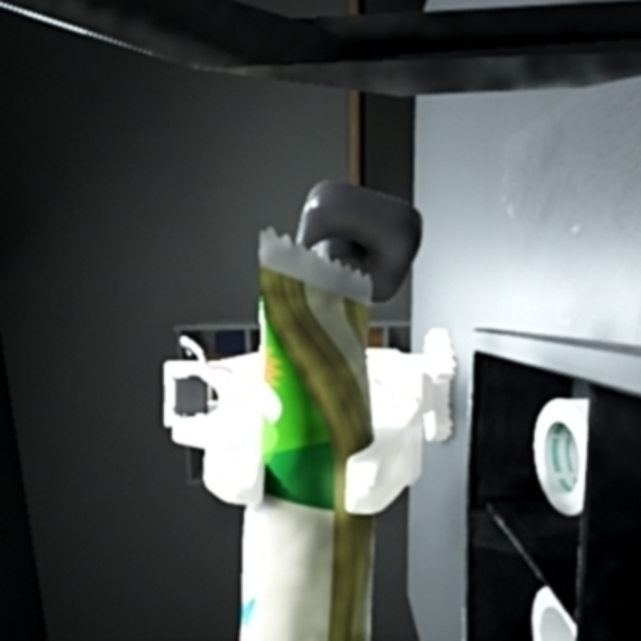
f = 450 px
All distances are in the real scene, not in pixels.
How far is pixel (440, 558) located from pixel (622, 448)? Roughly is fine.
~39 cm.
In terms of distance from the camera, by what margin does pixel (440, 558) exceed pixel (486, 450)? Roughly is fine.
~24 cm.
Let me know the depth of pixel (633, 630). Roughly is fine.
~12 cm.
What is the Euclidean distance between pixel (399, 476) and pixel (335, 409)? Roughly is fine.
~3 cm.
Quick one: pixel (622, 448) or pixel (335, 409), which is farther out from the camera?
Pixel (622, 448).
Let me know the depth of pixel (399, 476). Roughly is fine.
~10 cm.
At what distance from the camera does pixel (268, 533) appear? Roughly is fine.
~9 cm.
